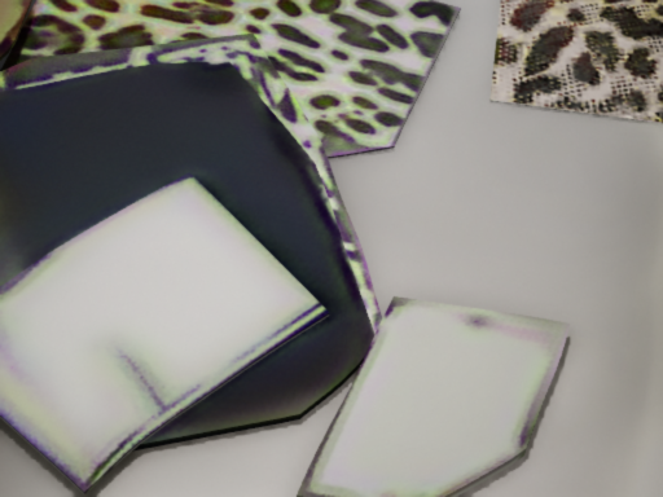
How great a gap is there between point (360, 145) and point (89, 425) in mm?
197

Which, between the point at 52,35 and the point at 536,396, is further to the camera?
the point at 52,35

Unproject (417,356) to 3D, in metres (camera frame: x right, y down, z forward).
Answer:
(0.036, 0.045, 0.740)

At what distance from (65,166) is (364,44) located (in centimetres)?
16.4

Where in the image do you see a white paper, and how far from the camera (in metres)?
(166, 320), 0.744 metres

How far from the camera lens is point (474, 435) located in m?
0.718

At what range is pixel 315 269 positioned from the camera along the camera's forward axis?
768mm

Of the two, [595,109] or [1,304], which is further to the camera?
[595,109]

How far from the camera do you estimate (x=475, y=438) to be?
2.353 ft

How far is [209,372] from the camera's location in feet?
2.393

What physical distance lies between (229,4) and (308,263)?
0.562ft

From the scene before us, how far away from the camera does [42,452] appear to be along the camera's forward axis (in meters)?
0.701

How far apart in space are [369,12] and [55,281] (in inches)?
8.95

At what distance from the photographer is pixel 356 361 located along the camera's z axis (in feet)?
2.427

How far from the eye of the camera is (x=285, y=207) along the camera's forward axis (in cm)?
78.9

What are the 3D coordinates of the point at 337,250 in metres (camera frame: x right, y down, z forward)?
(0.003, 0.001, 0.776)

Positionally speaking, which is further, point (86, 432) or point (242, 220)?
point (242, 220)

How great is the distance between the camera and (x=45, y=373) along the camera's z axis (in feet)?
2.376
